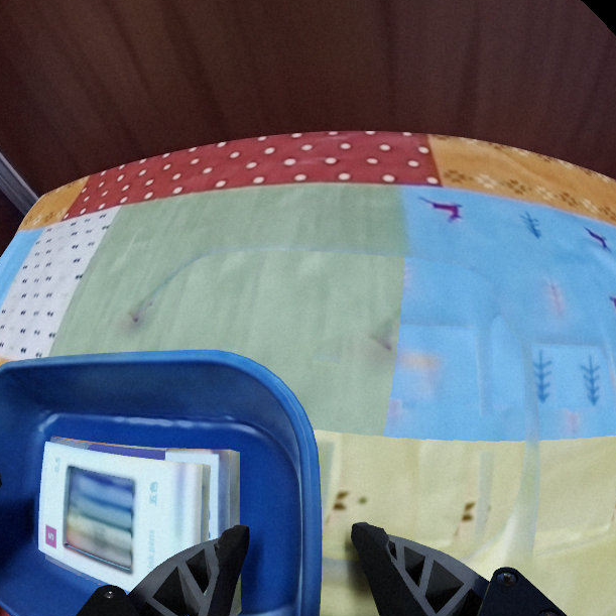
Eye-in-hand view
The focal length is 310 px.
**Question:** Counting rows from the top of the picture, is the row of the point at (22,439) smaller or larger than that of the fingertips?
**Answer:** The row number is smaller for the point at (22,439).

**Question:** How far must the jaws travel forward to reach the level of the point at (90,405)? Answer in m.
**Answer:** Still 0.077m.

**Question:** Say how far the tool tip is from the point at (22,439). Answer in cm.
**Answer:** The point at (22,439) is 22.4cm away.

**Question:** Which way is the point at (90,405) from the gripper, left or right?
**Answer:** Confirmed: left.

